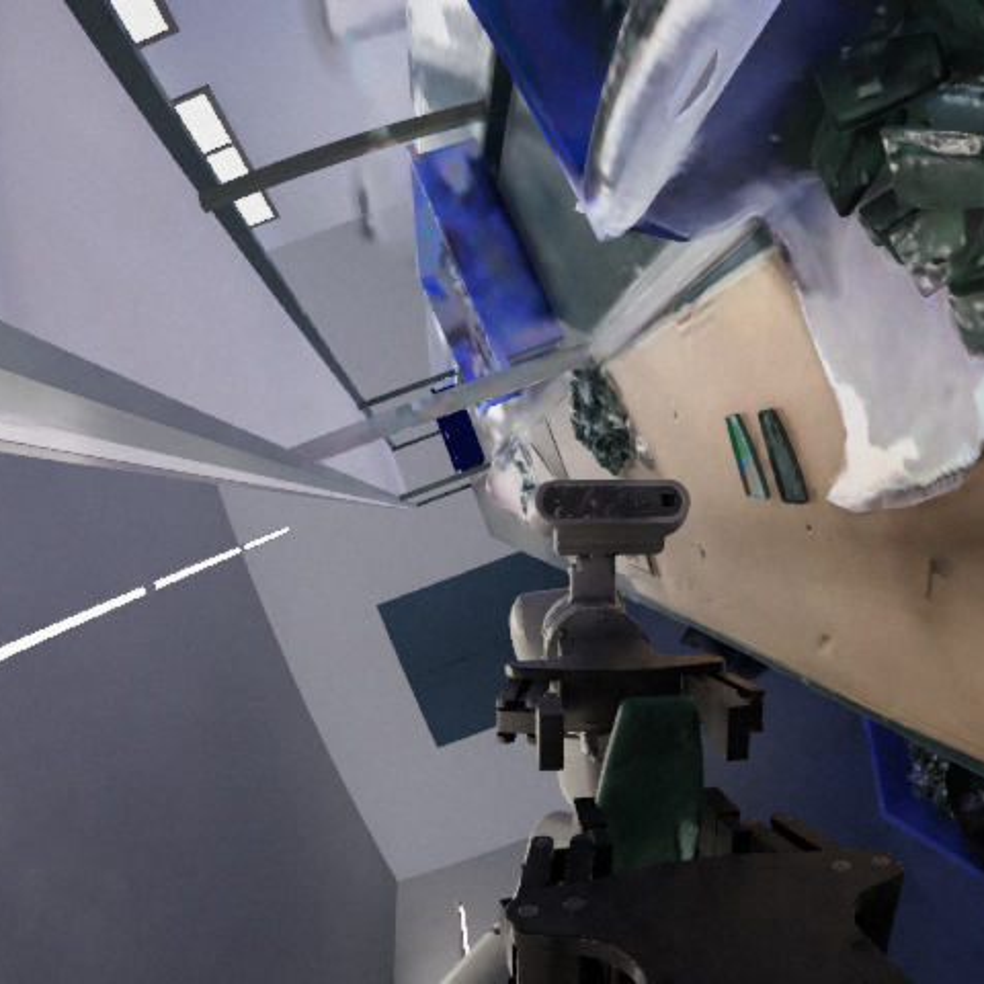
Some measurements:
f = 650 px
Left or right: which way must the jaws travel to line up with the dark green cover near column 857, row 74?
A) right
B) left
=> A
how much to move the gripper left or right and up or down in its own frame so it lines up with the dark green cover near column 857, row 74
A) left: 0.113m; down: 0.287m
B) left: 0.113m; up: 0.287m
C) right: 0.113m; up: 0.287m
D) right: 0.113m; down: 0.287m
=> C
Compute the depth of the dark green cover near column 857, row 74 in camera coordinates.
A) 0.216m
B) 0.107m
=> A
